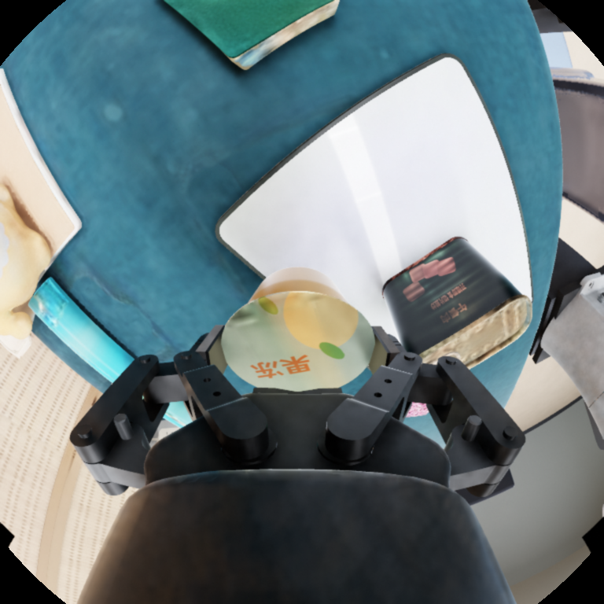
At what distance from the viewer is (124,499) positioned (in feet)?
1.65

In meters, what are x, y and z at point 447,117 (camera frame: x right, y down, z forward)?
(0.101, -0.128, 0.132)

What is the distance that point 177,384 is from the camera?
0.328 feet

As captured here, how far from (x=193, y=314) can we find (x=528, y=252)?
1.146ft

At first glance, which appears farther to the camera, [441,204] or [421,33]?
[441,204]

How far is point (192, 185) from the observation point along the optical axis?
16.7 cm

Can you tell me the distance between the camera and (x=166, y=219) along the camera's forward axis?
0.596 feet

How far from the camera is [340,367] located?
0.475 feet

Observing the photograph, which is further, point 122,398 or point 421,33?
point 421,33

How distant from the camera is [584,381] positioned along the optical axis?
0.662 ft

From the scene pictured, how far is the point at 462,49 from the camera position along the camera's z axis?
9.9cm

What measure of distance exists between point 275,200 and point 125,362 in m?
0.25

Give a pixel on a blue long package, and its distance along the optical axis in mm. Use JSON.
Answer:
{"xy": [108, 362], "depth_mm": 242}

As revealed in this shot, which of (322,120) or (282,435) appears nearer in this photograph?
(282,435)

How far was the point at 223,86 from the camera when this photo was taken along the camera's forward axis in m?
0.12

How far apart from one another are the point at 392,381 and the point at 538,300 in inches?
13.11

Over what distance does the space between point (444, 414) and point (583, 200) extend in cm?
42.3

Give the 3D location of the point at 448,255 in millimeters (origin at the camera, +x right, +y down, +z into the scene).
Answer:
(117, -37, 186)
